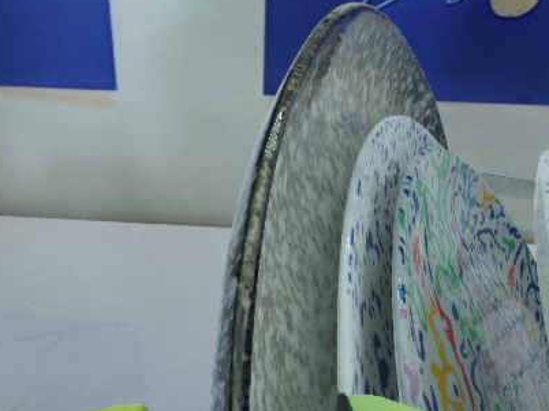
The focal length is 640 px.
Prompt: Which is farther from the spot the photo was taken from, pixel column 492, row 231 or pixel column 419, row 33?
(1) pixel column 419, row 33
(2) pixel column 492, row 231
Response: 1

Prompt: Tell me the distance from the viewpoint to pixel column 512, row 52.
(1) 51 centimetres
(2) 29 centimetres
Response: 1

Prompt: What's the depth to pixel column 12, row 47?
(1) 94 centimetres
(2) 52 centimetres
Response: 2

Prompt: Please report the distance between the lens and pixel column 40, row 296.
(1) 19 centimetres
(2) 50 centimetres
(3) 31 centimetres
(4) 81 centimetres
Response: 2

